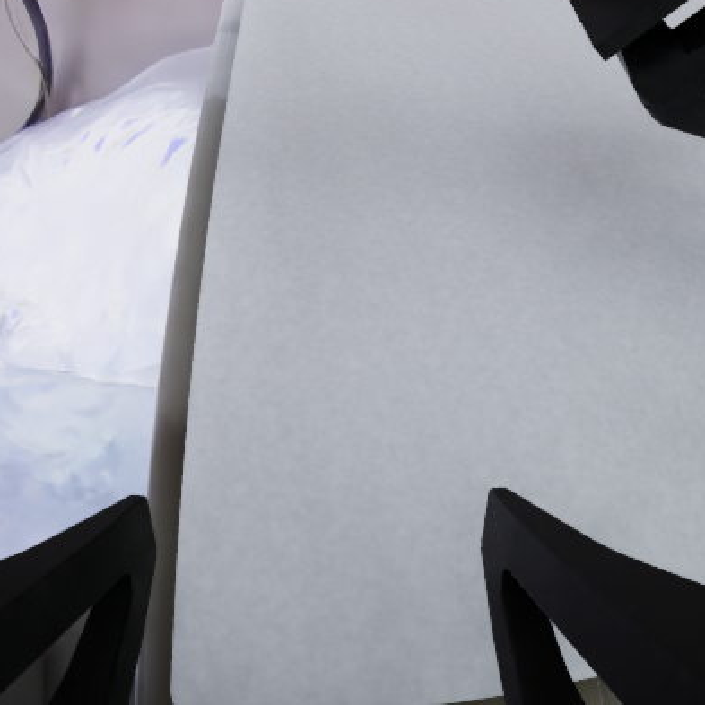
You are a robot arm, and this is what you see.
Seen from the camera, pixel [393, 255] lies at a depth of 216 millimeters.
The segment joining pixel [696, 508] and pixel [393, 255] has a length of 128 millimeters.
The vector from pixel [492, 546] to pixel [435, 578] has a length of 54 millimeters.
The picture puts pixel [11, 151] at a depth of 1051 millimeters.
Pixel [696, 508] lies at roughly 161 millimeters from the camera.
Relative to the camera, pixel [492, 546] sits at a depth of 103 millimeters.
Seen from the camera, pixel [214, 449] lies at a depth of 174 millimeters.
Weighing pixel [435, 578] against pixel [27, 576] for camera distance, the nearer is pixel [27, 576].
